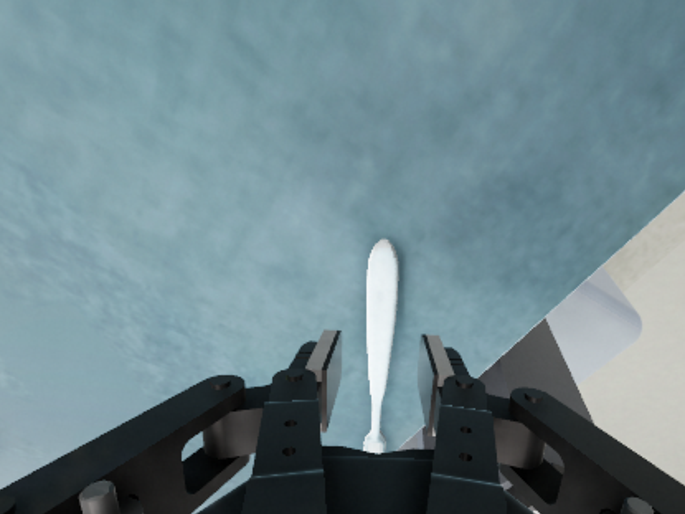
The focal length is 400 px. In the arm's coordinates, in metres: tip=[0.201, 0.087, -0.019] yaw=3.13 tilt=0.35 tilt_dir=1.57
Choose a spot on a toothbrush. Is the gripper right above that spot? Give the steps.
Toothbrush: pixel (378, 334)
Spot straight below the gripper: (383, 280)
Gap right in the image ≈ -0.002 m
Gap up in the image ≈ -0.036 m
Image right, in the arm's axes = (cos(yaw), sin(yaw)) = (cos(3.13), sin(3.13)) = (-1.000, 0.012)
Image up, in the arm's axes = (-sin(yaw), cos(yaw)) = (-0.012, -1.000)
Move = gap right * image right + gap up * image up = -0.002 * (-1.000, 0.012) + (-0.036) * (-0.012, -1.000) = (0.002, 0.036) m
Goal = tip + move = (0.201, 0.087) + (0.002, 0.036) = (0.203, 0.123) m
Distance to move = sqrt(0.002^2 + 0.036^2) = 0.036 m
Lined up (within 0.02 m)? 0.036 >= 0.02, so no
